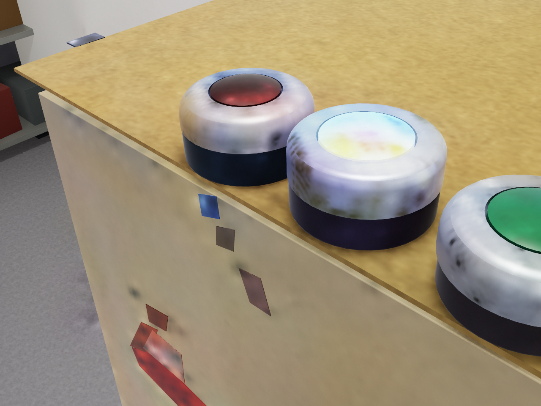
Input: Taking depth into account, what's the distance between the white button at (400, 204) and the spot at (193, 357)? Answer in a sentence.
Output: The vector from the white button at (400, 204) to the spot at (193, 357) has a length of 232 mm.
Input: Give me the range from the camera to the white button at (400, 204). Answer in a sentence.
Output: From where the picture was taken, the white button at (400, 204) is about 258 mm away.
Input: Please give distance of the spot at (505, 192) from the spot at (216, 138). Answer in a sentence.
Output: The actual distance between the spot at (505, 192) and the spot at (216, 138) is close to 136 mm.
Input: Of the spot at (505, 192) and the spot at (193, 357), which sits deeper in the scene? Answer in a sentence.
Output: From the camera's viewpoint, the farther of the spot at (505, 192) and the spot at (193, 357) is the spot at (193, 357).
